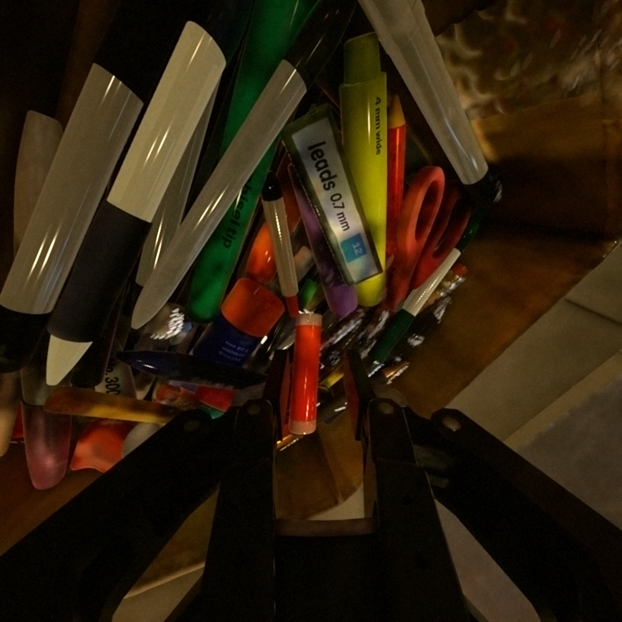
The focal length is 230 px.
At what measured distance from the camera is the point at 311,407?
0.129 m

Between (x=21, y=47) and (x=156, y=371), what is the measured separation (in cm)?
8.3

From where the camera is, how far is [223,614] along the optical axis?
3.5 centimetres

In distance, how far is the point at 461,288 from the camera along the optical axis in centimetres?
14.8

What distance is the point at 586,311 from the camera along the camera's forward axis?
11.77 inches

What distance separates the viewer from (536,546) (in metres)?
0.058

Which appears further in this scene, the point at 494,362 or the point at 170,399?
the point at 494,362

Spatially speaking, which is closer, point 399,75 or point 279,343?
point 399,75

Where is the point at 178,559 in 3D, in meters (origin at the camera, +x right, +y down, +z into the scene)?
(-0.064, 0.120, 0.111)

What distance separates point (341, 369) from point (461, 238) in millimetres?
123

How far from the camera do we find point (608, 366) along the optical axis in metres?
0.496

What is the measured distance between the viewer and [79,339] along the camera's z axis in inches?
2.49

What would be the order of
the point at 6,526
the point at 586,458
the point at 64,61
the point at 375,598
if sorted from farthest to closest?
the point at 586,458 > the point at 6,526 > the point at 64,61 > the point at 375,598

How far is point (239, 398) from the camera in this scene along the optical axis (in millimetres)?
90

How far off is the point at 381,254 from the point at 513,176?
2.47 inches

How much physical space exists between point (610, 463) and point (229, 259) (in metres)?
0.238

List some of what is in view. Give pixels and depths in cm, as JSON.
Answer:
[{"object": "translucent grey pen", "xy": [206, 215], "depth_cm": 6.9}, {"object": "scissors", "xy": [416, 245], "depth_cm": 11.1}, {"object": "black-grip pen", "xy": [97, 307], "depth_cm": 6.3}, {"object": "lead case", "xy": [312, 135], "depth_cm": 7.1}, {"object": "dark blue pen", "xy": [183, 370], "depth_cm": 8.5}, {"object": "red tube", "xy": [308, 379], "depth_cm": 13.0}]

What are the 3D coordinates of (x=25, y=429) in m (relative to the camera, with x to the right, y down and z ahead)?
(-0.101, 0.042, 0.081)
